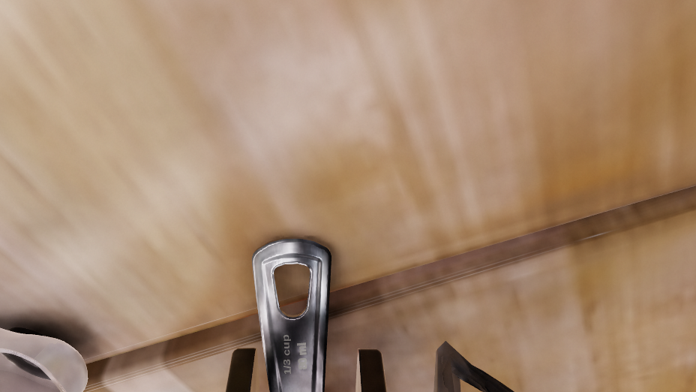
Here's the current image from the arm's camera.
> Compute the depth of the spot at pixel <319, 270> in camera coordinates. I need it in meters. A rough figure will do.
Maybe 0.11 meters.
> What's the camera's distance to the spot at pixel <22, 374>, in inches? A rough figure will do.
Looks like 5 inches.
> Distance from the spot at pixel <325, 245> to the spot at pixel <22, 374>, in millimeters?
I get 112 millimeters.
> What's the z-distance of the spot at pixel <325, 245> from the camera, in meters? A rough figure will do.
Roughly 0.11 meters from the viewpoint.
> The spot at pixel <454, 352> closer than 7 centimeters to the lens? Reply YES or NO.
NO
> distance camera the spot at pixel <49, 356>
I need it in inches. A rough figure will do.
4 inches or so.
